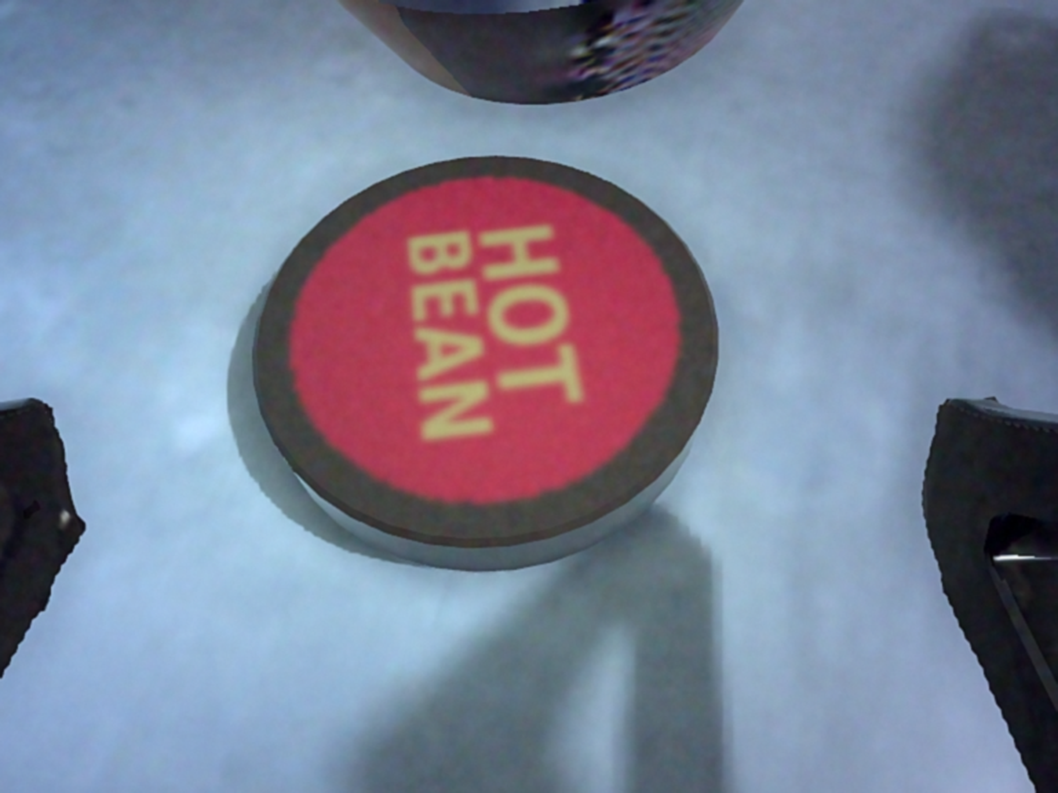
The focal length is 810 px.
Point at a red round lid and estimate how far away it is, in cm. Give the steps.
Position in the image: (481, 313)
Edges: (267, 289), (696, 432)
Size in the image = sqrt((696 - 267)**2 + (432 - 289)**2) = 452 px
Real size ~ 7.0 cm
Distance = focal length * real size / size in the image = 810 * 7.0 / 452 = 12.5 cm
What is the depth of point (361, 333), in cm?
12.3
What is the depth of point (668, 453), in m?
0.112
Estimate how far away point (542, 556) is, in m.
0.114
